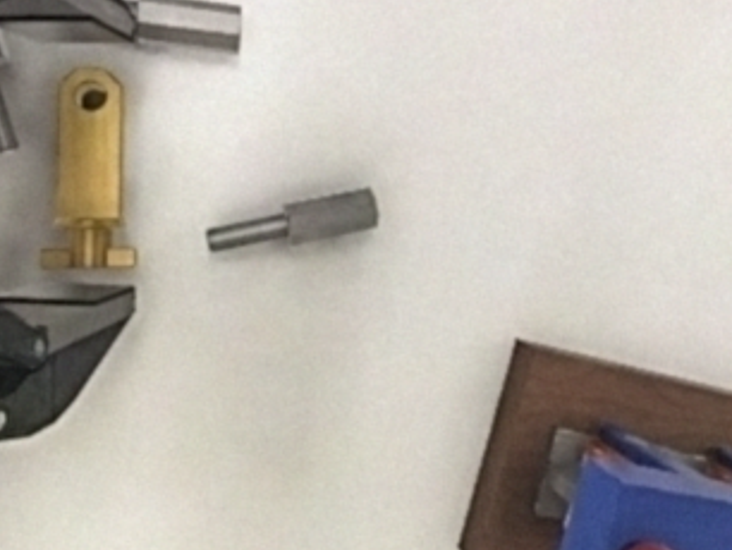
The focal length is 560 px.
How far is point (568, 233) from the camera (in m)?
0.220
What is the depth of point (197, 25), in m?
0.167
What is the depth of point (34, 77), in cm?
17.1
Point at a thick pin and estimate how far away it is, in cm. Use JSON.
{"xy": [161, 20], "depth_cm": 16.5}
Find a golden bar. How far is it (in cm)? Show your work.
Location: (80, 214)
Endpoints: (89, 67), (89, 267)
Apparent size = 267 − 67 = 200 px
Real size ≈ 6.0 cm
Depth = focal length × real size ÷ apparent size = 560 × 6.0 ÷ 200 = 16.8 cm
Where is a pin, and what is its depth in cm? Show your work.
Location: (300, 214)
Endpoints: (205, 241), (377, 206)
Apparent size = √((377 − 205)² + (241 − 206)²) = 176 px
Real size ≈ 5.6 cm
Depth = focal length × real size ÷ apparent size = 560 × 5.6 ÷ 176 = 17.8 cm
